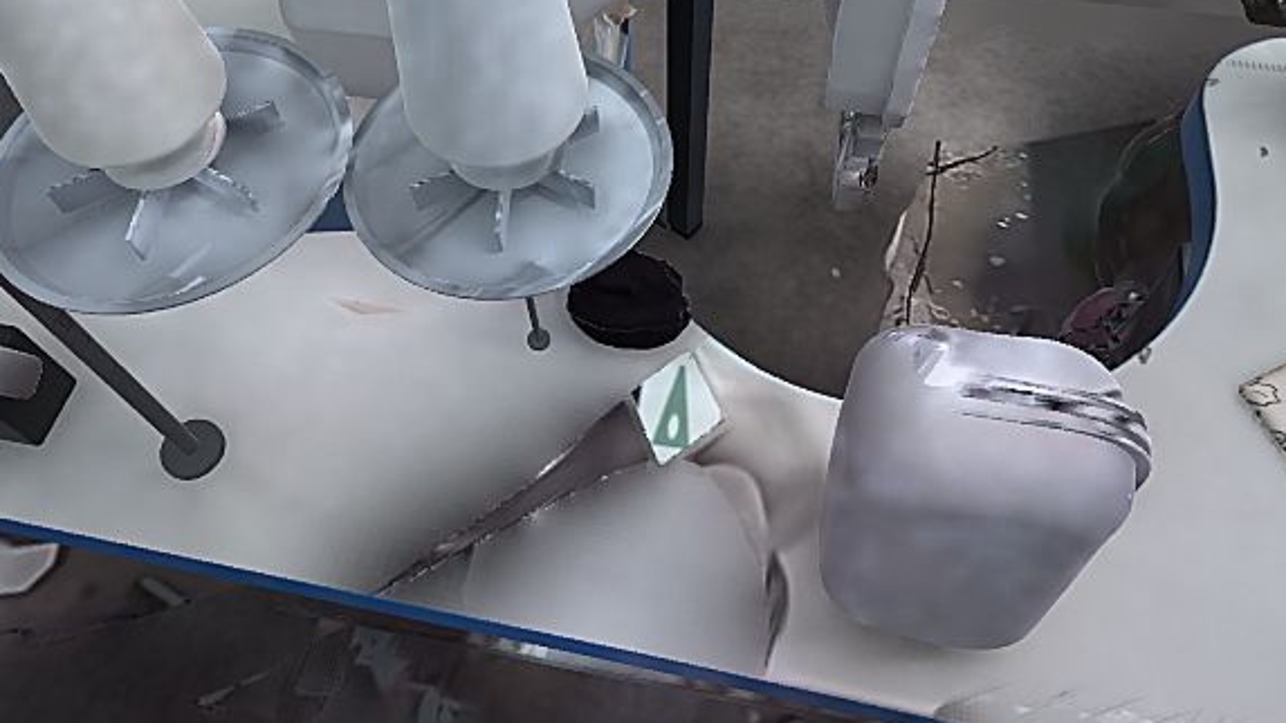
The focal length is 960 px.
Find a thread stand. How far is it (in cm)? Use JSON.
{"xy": [544, 241], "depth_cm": 37.1}
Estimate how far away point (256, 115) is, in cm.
38.9
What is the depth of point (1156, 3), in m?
1.897
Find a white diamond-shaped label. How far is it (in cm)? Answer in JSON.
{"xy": [694, 414], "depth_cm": 62.2}
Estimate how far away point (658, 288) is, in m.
0.616
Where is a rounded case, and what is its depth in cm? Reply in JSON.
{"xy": [912, 492], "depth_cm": 37.2}
